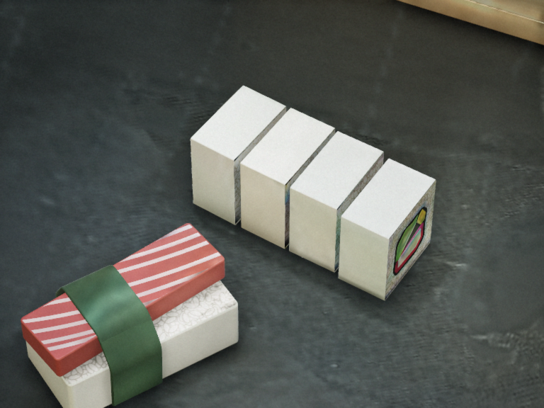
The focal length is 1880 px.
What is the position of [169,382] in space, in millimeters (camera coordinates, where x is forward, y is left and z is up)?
(688, 37, -65)

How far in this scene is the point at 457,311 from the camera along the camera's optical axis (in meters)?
0.711

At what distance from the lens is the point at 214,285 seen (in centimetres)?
68.9

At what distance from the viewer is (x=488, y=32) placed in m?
0.814

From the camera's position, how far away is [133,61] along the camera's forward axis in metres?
0.801

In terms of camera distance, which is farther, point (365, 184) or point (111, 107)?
point (111, 107)

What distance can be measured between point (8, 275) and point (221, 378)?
0.315 feet

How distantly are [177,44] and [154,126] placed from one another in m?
0.050

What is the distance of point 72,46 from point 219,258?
167 mm

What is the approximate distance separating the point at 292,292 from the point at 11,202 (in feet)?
0.394

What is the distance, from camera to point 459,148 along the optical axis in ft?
2.519

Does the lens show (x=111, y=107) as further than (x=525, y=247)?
Yes

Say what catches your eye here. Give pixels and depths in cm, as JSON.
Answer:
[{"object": "white block", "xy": [404, 218], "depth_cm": 69.3}]

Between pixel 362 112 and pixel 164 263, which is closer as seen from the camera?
pixel 164 263

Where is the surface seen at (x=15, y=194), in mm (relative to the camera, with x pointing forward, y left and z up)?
(750, 102, 4)

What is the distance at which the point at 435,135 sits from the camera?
77.3 centimetres

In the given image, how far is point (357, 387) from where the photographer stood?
687 millimetres

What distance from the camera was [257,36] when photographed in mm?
812
